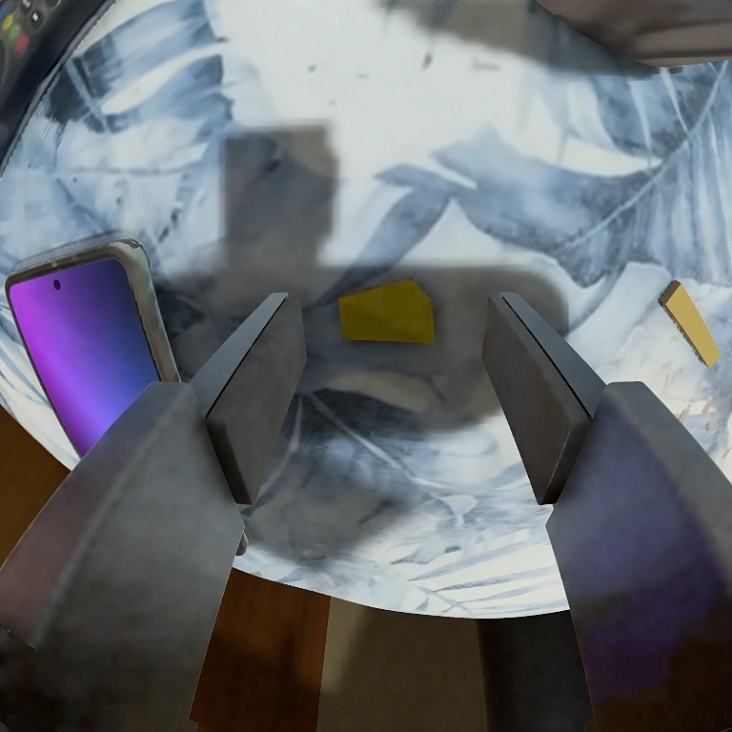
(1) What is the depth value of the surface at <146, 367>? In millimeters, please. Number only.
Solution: 106
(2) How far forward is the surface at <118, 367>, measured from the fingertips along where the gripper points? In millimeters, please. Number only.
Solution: 5
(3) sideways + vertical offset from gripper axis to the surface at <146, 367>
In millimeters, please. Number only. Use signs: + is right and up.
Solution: (-79, -17)
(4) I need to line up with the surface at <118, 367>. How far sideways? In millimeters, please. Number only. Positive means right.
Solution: -92
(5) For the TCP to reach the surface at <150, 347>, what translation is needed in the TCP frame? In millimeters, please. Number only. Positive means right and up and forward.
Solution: (-75, -10, 5)
